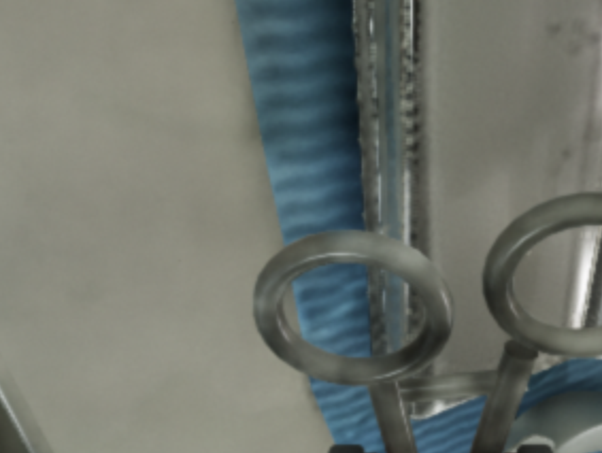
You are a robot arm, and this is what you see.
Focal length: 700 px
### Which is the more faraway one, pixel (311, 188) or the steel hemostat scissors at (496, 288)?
pixel (311, 188)

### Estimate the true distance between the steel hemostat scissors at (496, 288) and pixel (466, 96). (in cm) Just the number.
7.3

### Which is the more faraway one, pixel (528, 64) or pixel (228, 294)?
pixel (228, 294)

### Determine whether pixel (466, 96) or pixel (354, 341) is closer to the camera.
pixel (466, 96)

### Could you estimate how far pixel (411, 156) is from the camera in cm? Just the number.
14.6

